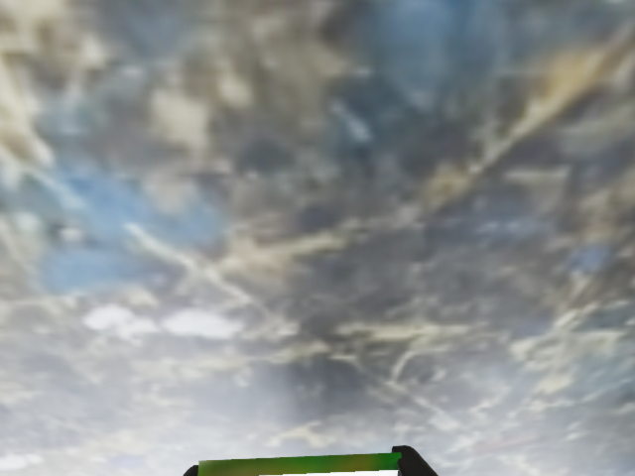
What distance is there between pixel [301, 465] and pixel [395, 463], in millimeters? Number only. 13
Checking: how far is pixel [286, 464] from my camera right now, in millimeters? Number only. 101
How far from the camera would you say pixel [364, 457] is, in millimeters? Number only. 102
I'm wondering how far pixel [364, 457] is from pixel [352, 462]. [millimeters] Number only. 2
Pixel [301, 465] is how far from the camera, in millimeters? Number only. 101
